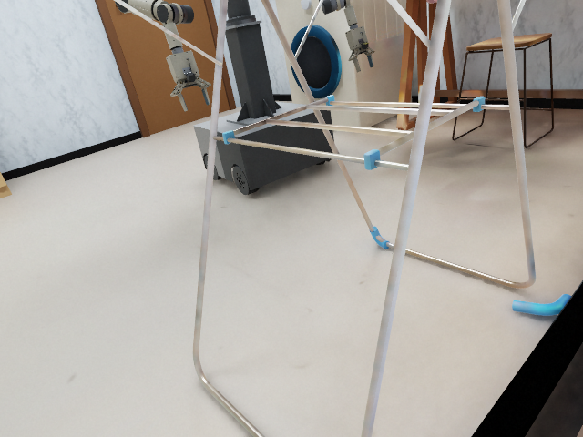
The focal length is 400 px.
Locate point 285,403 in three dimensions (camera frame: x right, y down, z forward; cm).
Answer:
(-1.2, 36.9, 78.8)

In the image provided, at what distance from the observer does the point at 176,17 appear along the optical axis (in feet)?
4.292

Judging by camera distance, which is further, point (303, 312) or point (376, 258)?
point (376, 258)

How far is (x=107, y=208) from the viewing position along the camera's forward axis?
1984mm

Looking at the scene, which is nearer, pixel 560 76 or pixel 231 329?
pixel 231 329

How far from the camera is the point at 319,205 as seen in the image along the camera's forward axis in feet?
5.221

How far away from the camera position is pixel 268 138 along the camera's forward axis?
66.82 inches

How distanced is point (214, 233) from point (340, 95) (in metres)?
1.328

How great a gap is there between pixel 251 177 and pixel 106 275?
686 mm

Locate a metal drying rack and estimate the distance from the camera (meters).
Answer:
(508,48), 0.543 meters

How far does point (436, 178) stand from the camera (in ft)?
5.324

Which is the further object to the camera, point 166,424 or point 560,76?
point 560,76

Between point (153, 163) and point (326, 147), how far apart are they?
1305mm

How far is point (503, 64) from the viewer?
230.0 centimetres

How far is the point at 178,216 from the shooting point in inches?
68.57

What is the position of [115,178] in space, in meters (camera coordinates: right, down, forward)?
(-1.090, -0.245, 2.449)

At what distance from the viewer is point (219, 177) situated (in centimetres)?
203.9

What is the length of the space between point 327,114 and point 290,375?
1298 millimetres
